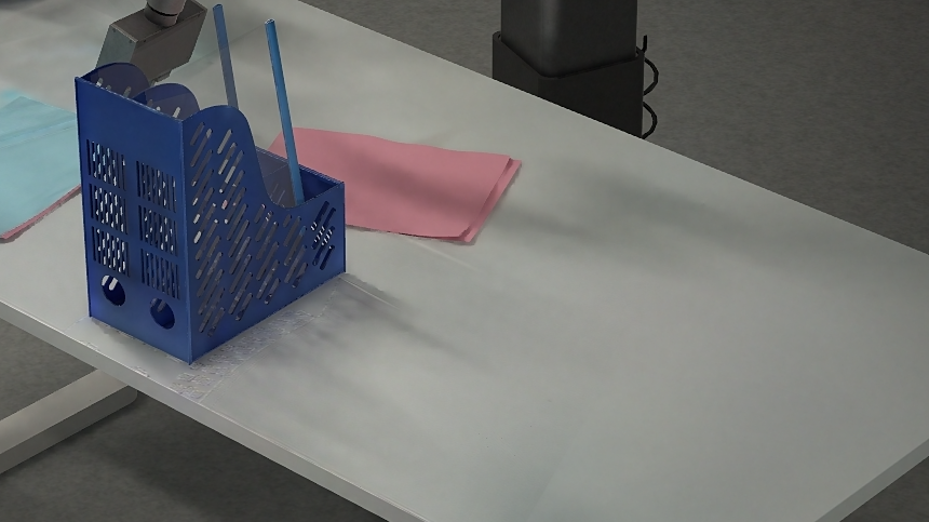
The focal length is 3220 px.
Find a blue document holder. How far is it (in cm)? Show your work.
Pixel: (104, 120)
Endpoints: (83, 218), (344, 202)
Span in the image = √((344 - 83)² + (218 - 202)²) = 261 px
Real span ≈ 31.0 cm
Distance from the camera = focal length × real span / span in the image = 3220 × 31.0 / 261 = 382.5 cm
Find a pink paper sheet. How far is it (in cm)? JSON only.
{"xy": [493, 197], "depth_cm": 394.3}
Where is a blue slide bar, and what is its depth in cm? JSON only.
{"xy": [274, 56], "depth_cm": 368.4}
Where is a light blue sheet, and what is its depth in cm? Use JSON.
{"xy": [25, 170], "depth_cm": 402.1}
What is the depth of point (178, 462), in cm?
481.4
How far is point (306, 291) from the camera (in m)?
3.758
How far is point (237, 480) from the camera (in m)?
4.771
